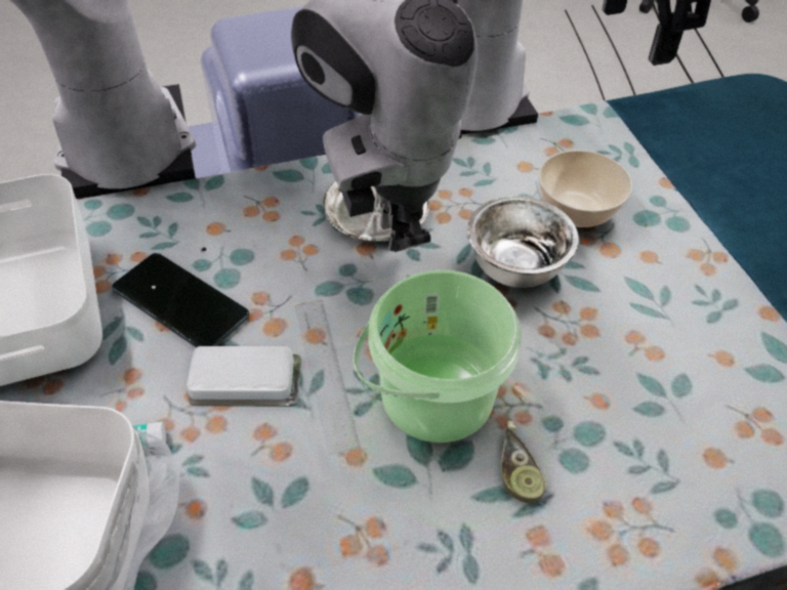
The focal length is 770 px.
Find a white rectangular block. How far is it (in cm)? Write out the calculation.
Pixel: (231, 366)
Edge pixels: (188, 376), (300, 376)
Size in pixels = 300 - 188 = 112 px
Actual size ≈ 11.7 cm
Depth = focal length × actual size / size in pixels = 770 × 11.7 / 112 = 80.4 cm
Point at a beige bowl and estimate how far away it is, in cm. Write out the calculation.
Pixel: (602, 190)
Edge pixels: (549, 156), (618, 212)
Size in pixels = √((618 - 549)² + (212 - 156)²) = 89 px
Actual size ≈ 11.9 cm
Depth = focal length × actual size / size in pixels = 770 × 11.9 / 89 = 103.0 cm
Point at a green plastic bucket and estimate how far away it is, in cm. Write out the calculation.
Pixel: (446, 356)
Edge pixels: (397, 426), (475, 276)
Size in pixels = √((475 - 397)² + (426 - 276)²) = 169 px
Actual size ≈ 17.2 cm
Depth = focal length × actual size / size in pixels = 770 × 17.2 / 169 = 78.4 cm
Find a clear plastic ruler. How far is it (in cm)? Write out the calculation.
Pixel: (326, 379)
Edge pixels: (312, 381), (341, 374)
Size in pixels = √((341 - 312)² + (381 - 374)²) = 30 px
Actual size ≈ 3.2 cm
Depth = focal length × actual size / size in pixels = 770 × 3.2 / 30 = 82.1 cm
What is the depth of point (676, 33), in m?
0.662
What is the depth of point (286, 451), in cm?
77.6
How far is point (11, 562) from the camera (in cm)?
67.7
